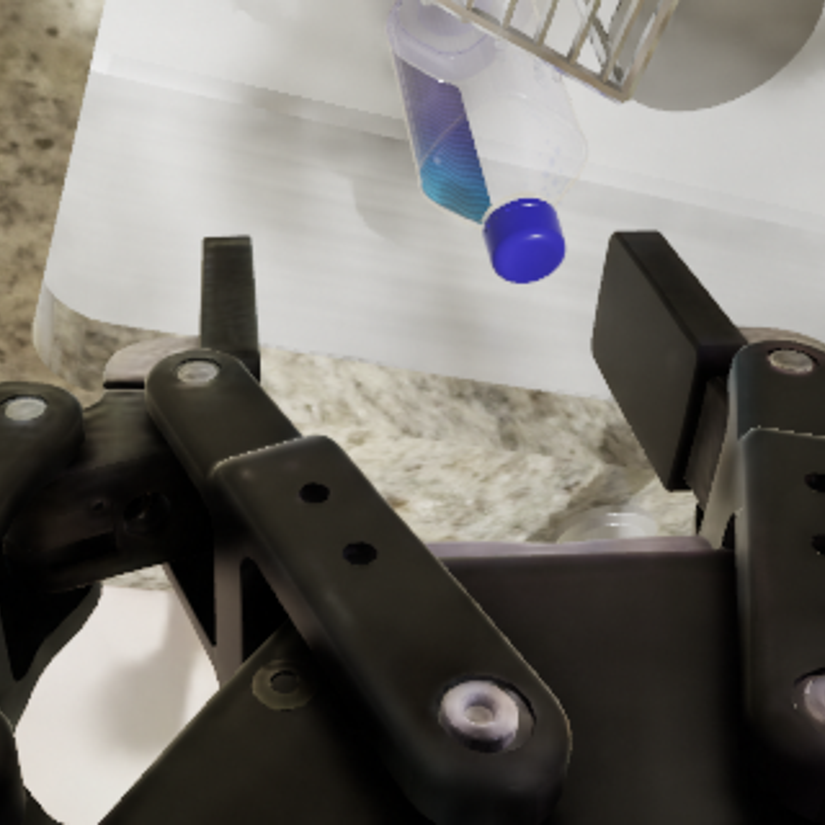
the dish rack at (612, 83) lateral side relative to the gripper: right
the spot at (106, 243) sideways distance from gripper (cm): left 8.5
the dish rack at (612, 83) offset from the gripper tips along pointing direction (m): 0.218
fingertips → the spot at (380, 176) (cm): 43.6
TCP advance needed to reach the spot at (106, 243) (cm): 30.7
